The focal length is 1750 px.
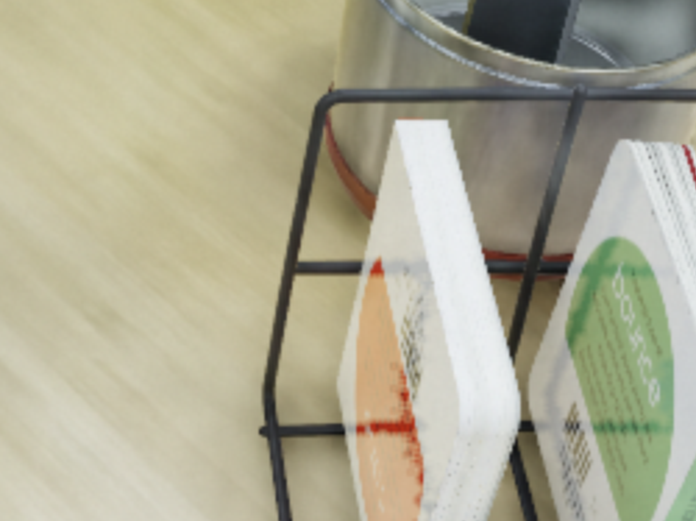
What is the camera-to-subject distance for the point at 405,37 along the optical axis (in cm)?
48.8

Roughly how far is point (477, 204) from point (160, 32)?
147mm

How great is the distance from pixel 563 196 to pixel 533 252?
0.05 meters

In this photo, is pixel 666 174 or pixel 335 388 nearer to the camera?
pixel 666 174

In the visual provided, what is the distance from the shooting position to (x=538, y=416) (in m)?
0.49

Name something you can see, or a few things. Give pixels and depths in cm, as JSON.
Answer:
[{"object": "white book", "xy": [608, 422], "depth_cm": 43.4}]

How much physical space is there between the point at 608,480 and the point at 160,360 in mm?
134

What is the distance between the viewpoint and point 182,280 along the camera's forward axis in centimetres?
51.6

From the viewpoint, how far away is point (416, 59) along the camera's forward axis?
1.604 feet

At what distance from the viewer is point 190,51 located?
0.59 m

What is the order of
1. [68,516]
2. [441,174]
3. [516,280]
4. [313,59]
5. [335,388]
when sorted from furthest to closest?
[313,59] > [516,280] > [335,388] > [68,516] > [441,174]

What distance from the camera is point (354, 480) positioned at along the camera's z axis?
1.530 feet

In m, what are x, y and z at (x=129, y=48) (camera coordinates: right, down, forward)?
(-0.073, -0.071, 0.588)

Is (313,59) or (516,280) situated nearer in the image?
(516,280)

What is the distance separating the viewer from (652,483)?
15.95 inches

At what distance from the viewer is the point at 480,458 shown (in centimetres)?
37.2

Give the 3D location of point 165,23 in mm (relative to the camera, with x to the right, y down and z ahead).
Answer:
(-62, -81, 600)
